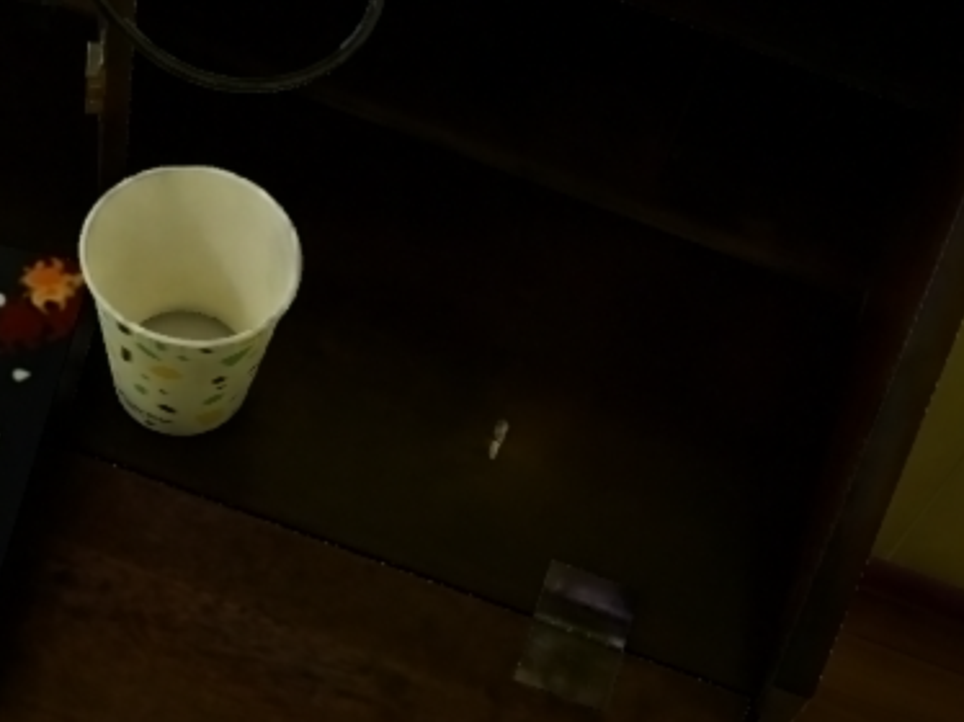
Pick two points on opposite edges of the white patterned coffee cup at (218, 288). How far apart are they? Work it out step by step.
True size ≈ 8.5 cm
Edge pixels: (101, 322), (301, 265)
Apparent size = √((301 − 101)² + (322 − 265)²) = 208 px
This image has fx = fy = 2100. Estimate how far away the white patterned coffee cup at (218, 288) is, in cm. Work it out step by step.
Depth = focal length × true size ÷ apparent size = 2100 × 8.5 ÷ 208 = 85.8 cm
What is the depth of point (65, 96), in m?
1.03
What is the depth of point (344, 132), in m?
1.05
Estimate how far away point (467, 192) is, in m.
1.05
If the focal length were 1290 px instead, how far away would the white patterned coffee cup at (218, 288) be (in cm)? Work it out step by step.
Depth = focal length × true size ÷ apparent size = 1290 × 8.5 ÷ 208 = 52.7 cm
